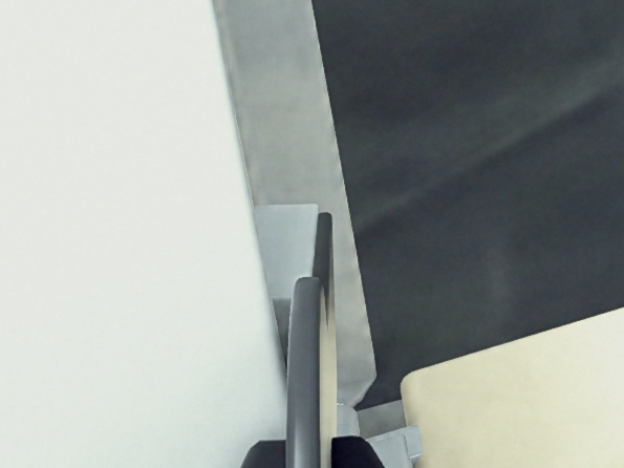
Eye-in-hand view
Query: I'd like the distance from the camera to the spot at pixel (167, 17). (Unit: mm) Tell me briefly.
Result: Roughly 102 mm.
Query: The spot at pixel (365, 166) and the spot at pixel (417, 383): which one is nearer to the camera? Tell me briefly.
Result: Pretty sure it's the spot at pixel (417, 383).
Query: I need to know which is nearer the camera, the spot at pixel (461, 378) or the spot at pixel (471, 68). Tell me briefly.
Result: The closer one is the spot at pixel (461, 378).
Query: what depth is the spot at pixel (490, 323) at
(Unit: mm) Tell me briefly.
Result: Depth: 766 mm.
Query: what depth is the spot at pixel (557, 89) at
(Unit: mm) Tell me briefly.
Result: 726 mm or so.
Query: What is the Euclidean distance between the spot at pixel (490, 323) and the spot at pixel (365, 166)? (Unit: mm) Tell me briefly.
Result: Around 155 mm, point to point.
